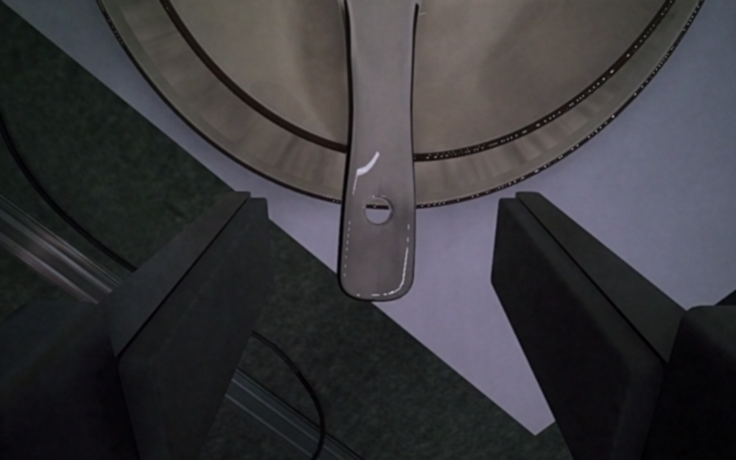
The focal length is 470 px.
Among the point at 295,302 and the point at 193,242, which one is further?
the point at 295,302

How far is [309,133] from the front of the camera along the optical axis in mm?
105

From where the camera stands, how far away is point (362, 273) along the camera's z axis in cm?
10.0

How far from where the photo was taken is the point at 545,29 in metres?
0.127

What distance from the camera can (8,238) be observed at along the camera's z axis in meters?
0.841

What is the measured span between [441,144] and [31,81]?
888 millimetres

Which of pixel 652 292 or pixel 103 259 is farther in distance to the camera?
pixel 103 259

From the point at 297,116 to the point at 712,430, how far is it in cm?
9.5

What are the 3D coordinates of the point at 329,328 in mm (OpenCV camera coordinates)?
(-75, 193, 920)

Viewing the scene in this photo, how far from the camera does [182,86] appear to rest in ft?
0.481

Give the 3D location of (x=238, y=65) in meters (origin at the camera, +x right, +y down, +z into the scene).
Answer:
(-0.030, -0.038, 0.108)

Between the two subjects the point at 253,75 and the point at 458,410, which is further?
the point at 458,410

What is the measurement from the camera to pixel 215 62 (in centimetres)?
10.0

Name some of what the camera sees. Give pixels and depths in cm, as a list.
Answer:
- white ceramic soup spoon (383,116): 10.2 cm

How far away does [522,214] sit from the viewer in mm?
76

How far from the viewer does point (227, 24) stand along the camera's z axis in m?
0.114

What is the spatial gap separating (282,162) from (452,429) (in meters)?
0.982

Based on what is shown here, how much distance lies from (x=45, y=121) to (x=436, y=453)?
991 millimetres
